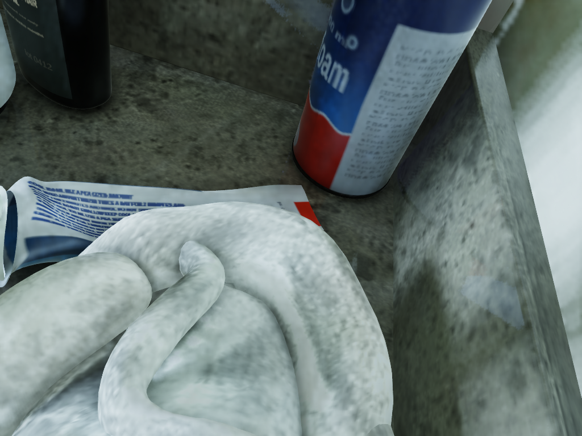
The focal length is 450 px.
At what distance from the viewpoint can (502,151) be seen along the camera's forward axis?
0.17 metres

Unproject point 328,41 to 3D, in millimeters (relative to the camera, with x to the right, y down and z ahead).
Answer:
(16, -78, 199)

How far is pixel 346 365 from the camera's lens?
0.13 m

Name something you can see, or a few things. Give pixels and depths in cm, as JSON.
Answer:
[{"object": "can", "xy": [382, 47], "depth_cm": 17.9}]

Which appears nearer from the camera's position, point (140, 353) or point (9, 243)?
point (140, 353)

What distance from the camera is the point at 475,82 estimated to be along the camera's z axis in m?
0.20

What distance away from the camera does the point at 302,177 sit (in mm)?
248

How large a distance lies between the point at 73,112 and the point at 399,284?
0.19 metres

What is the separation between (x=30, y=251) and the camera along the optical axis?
0.517 feet

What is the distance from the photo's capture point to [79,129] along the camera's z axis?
23.0 centimetres

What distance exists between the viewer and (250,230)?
15.6 centimetres

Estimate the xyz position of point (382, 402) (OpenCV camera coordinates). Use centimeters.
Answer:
(2.6, 5.2, 12.8)

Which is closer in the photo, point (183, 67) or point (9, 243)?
point (9, 243)

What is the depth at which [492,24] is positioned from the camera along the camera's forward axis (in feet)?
0.79

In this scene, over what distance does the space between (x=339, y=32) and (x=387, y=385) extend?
13.9 centimetres

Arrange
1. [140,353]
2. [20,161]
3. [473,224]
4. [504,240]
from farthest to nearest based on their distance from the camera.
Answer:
[20,161] > [473,224] > [504,240] > [140,353]

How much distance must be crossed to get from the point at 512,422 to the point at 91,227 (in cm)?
15.6

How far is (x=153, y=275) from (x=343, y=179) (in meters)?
0.12
